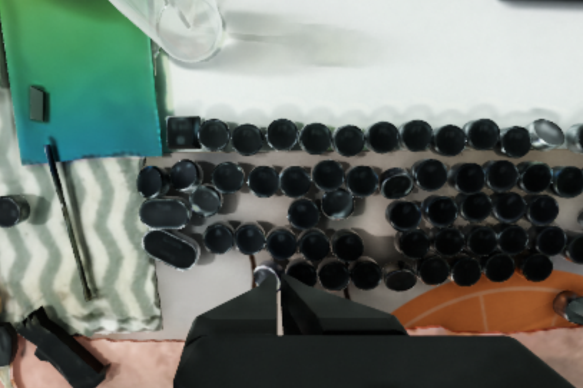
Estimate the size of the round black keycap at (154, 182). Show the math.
Actual size ≈ 1.8 cm
Endpoints: (136, 182), (170, 182)
Size in pixels = 170 - 136 = 34 px
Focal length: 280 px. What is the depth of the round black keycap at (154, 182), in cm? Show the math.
Distance = focal length · actual size / size in pixels = 280 · 1.8 / 34 = 14.8 cm
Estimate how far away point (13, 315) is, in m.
0.156
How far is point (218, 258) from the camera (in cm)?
15.5
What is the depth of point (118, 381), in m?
0.160
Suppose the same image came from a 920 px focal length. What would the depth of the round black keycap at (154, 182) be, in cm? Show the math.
Distance = focal length · actual size / size in pixels = 920 · 1.8 / 34 = 48.7 cm
